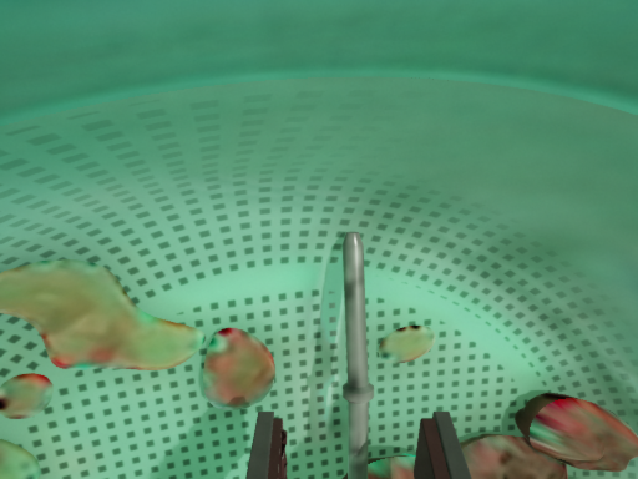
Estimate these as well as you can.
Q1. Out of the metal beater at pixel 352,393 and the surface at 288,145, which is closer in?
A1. The surface at 288,145 is the nearer one.

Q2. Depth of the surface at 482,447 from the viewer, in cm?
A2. Depth: 14.8 centimeters.

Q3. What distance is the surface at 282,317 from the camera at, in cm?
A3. About 13.4 centimeters.

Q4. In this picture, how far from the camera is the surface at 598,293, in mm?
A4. It's about 127 millimeters away.

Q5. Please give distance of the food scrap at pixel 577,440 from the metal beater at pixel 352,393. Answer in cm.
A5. About 6.5 centimeters.

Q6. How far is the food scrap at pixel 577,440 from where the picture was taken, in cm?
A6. About 13.6 centimeters from the camera.

